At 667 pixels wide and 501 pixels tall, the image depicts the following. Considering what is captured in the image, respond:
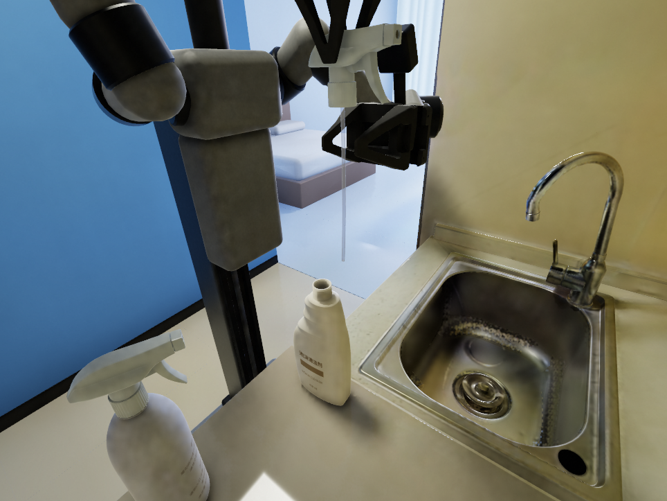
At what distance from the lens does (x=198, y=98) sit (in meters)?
0.50

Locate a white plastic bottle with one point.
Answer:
(327,327)

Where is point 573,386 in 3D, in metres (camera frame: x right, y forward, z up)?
(0.448, 0.601, -0.253)

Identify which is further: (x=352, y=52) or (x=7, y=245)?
(x=7, y=245)

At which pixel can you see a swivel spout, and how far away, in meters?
(616,178), 0.546 meters

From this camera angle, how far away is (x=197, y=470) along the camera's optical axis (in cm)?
36.3

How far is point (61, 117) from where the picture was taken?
1.20m

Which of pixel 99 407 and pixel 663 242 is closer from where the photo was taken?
pixel 663 242

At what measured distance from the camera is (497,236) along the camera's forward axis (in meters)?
0.86

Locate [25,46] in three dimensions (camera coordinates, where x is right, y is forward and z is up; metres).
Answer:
(-1.031, 1.073, 0.683)

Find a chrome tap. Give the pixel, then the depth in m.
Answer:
[582,289], 0.662 m

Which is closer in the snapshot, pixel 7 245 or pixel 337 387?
pixel 337 387

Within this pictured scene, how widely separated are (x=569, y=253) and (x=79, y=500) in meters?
1.70

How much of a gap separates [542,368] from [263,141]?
32.22 inches

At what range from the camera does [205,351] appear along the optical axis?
5.493ft

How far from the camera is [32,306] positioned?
1297 mm

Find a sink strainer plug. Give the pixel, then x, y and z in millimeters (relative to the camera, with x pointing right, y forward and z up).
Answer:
(489, 393), at (344, 712, -315)

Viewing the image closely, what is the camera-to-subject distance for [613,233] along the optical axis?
70.7cm

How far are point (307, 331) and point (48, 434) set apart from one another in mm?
1550

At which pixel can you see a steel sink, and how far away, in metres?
(454,343), 0.845 metres

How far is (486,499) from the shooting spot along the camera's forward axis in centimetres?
38.1

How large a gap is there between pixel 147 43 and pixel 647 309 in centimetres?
97.9
